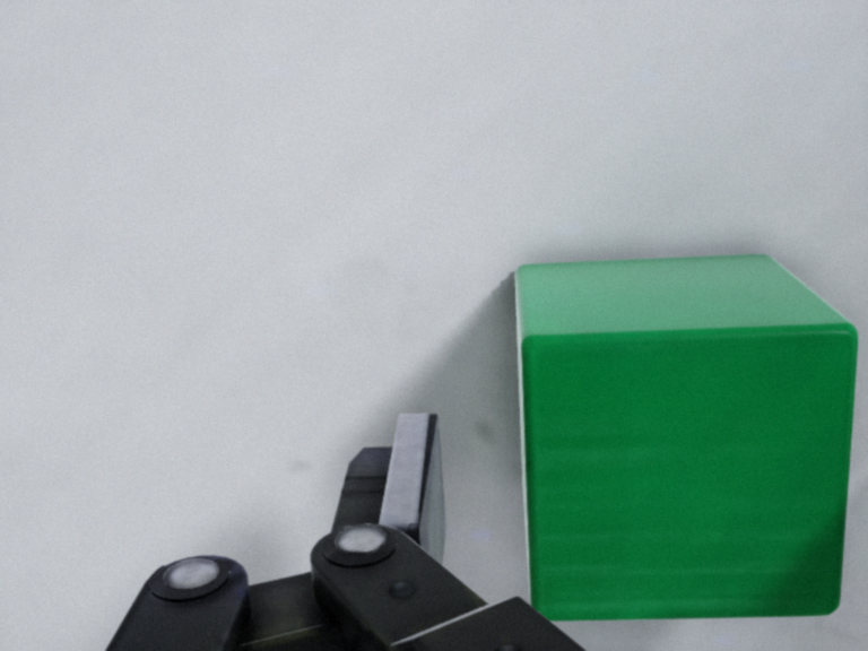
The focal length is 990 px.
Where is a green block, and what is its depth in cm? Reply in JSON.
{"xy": [642, 513], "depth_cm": 15.4}
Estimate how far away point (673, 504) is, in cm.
15.3
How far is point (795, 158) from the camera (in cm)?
18.6
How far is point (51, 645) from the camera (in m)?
0.228
